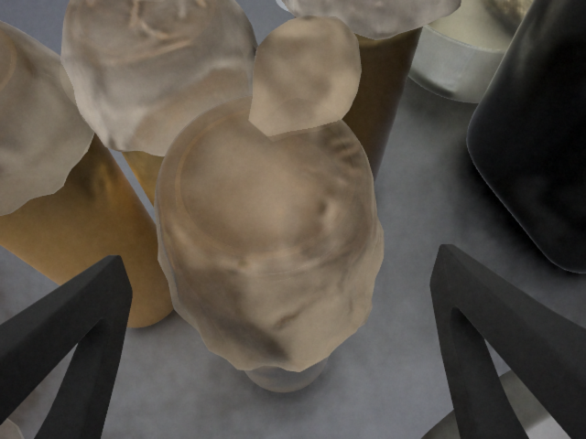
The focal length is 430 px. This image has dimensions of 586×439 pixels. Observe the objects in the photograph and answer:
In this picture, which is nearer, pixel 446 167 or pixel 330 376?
pixel 330 376

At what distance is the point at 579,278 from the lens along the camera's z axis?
0.28m

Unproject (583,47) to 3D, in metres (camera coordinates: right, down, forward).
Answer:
(0.139, -0.083, 0.208)

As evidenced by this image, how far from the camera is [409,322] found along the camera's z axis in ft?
0.88

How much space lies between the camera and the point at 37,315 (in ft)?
0.25

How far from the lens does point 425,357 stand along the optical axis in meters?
0.26

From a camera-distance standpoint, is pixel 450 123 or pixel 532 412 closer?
pixel 532 412

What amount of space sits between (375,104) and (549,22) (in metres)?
0.10

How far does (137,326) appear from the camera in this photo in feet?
0.87

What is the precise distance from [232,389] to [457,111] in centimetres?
26.8

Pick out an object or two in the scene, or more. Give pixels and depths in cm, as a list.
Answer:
- wrapped tan bottle [259,193]: 9.4 cm

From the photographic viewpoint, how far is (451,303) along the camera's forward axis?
0.09m

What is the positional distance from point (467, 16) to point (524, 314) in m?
0.40

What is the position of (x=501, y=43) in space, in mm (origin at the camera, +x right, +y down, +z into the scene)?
(183, -154, 380)

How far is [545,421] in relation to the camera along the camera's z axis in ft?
0.43

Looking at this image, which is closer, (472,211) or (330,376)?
(330,376)

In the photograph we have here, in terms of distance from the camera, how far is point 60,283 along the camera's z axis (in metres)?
0.20

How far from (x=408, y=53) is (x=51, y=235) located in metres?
0.16
